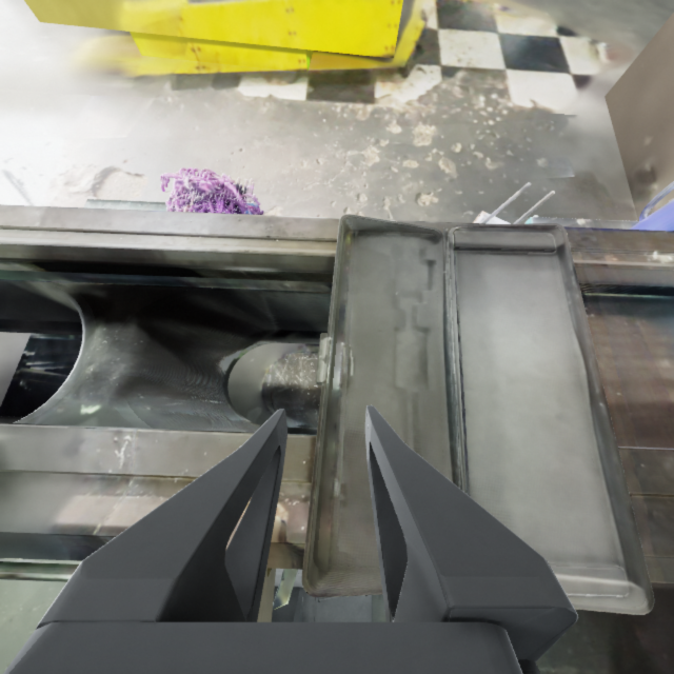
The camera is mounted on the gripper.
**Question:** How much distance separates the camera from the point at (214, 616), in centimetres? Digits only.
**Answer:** 5.6

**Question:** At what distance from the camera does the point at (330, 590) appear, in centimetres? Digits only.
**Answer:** 17.0

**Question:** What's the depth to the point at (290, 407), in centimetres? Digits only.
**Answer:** 69.4

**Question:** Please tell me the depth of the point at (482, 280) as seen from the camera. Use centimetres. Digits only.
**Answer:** 26.6

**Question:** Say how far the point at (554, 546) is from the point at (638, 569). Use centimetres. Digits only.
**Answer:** 4.7

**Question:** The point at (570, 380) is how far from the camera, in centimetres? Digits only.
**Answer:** 23.6

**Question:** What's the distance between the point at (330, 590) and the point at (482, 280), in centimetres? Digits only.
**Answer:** 27.6

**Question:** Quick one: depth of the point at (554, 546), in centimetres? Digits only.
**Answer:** 19.7

